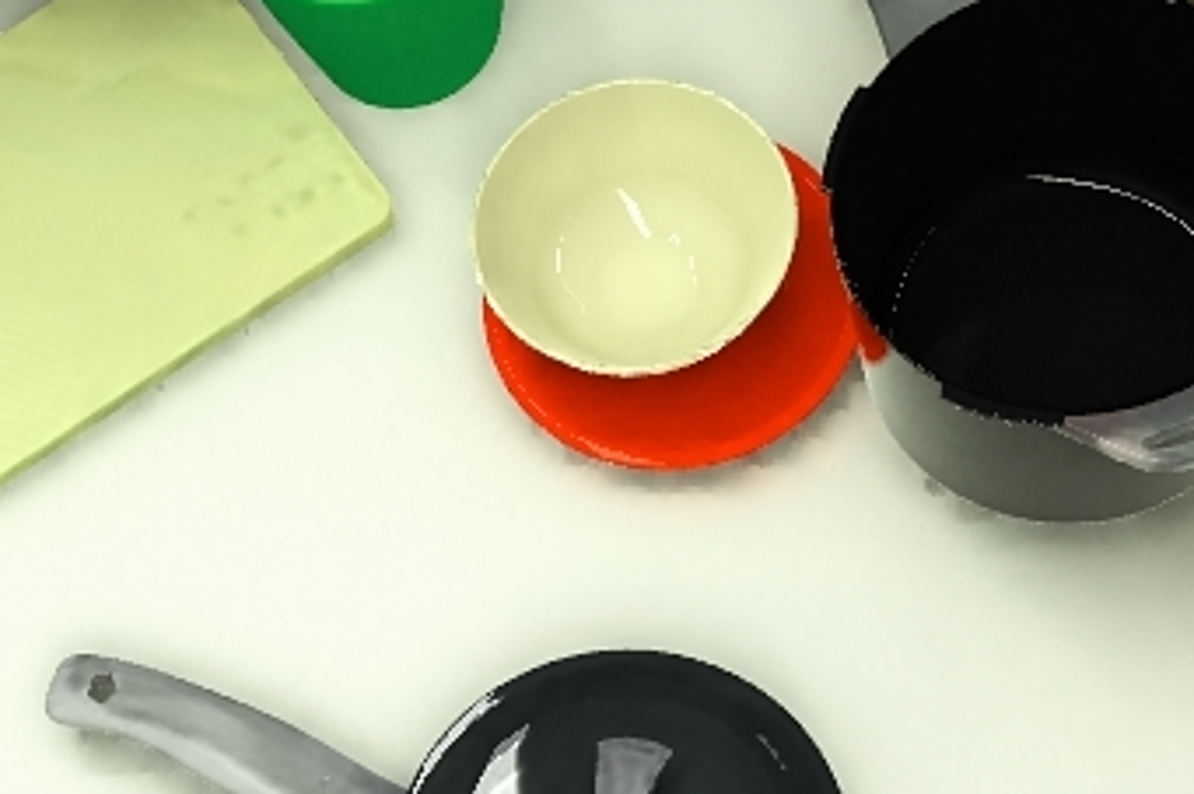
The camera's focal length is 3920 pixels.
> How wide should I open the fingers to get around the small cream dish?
Approx. 0.082 meters
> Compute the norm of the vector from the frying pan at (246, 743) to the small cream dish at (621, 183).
Approx. 0.181 meters
